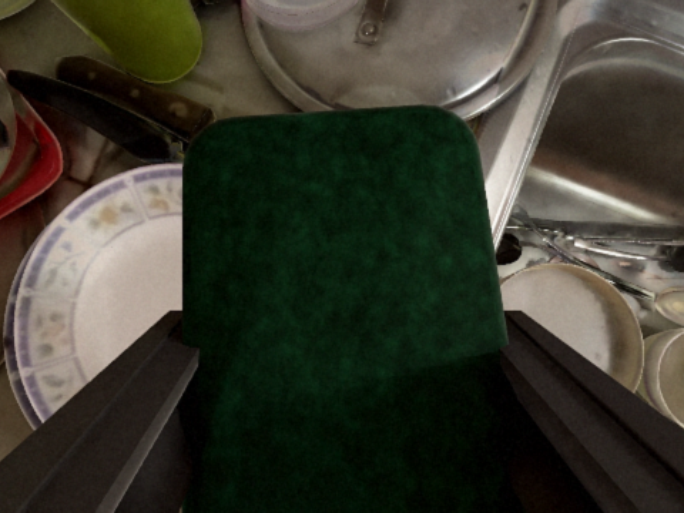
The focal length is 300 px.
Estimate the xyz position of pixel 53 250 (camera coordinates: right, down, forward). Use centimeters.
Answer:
(-17.8, -0.4, 17.1)

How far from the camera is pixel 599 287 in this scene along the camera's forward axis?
0.322 m

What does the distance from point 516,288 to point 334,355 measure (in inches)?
12.76

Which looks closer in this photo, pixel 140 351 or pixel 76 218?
pixel 140 351

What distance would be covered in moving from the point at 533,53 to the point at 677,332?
34.5cm

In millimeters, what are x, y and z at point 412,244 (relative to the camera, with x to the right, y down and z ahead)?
(14, -3, 62)

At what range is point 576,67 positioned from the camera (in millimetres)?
264

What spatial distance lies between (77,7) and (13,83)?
0.349 feet

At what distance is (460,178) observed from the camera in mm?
64

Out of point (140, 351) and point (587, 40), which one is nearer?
point (140, 351)

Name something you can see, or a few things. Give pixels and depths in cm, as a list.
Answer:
- kitchen knife (146, 147): 19.4 cm

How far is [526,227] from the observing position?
0.382 meters

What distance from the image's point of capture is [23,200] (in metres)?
0.192

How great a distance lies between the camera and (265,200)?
0.061 m

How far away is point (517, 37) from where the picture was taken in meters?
0.223

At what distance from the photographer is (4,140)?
13.5 centimetres

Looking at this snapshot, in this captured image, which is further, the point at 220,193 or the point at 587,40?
the point at 587,40

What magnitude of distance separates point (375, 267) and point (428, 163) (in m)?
0.025
